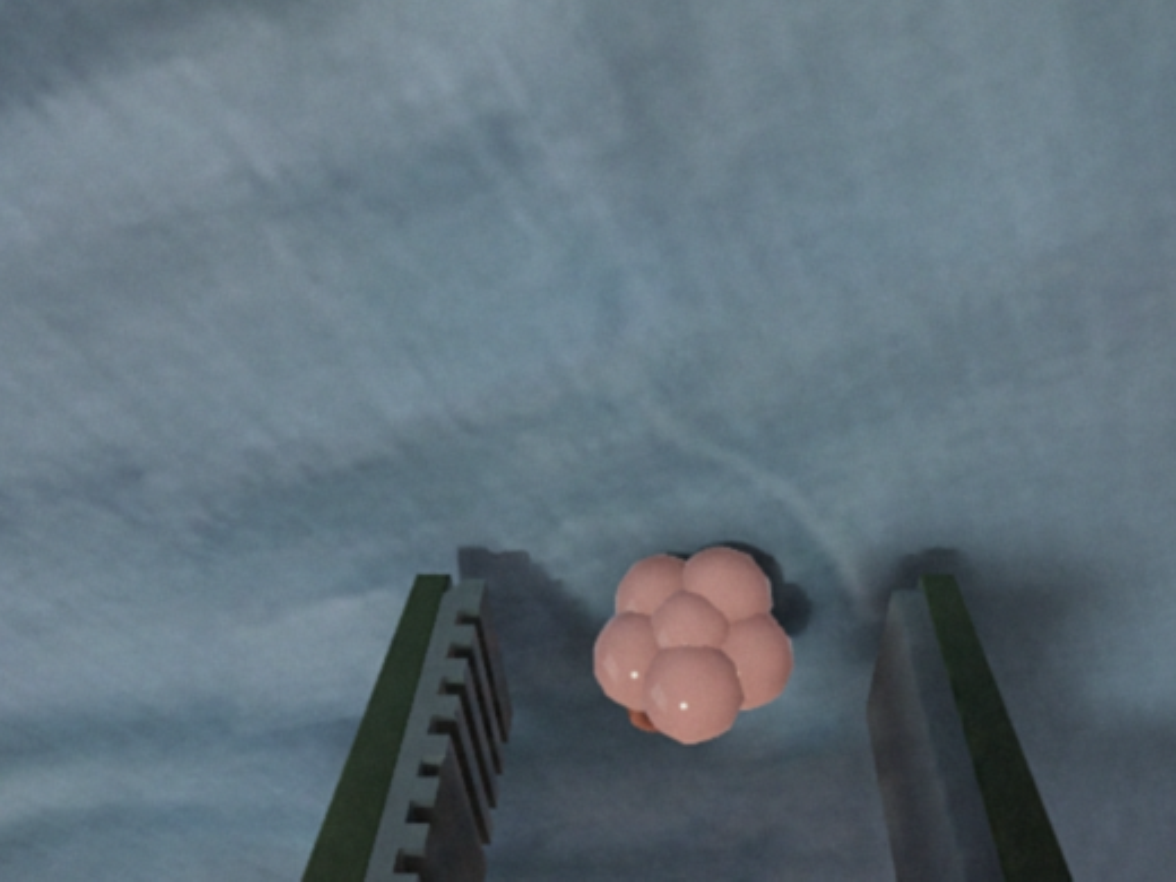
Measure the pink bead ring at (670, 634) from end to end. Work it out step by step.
Actual span: about 2.1 cm
Edge pixels: (655, 554), (720, 734)
Span in pixels = sqrt((720 - 655)^2 + (734 - 554)^2) = 191 px
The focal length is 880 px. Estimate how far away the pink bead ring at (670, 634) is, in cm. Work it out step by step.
Depth = focal length * actual span / span in pixels = 880 * 2.1 / 191 = 9.7 cm
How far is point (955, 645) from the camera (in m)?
0.084
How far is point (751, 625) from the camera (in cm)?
9.2
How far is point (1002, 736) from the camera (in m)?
0.077
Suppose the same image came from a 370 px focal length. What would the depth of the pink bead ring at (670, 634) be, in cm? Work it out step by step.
Depth = focal length * actual span / span in pixels = 370 * 2.1 / 191 = 4.1 cm
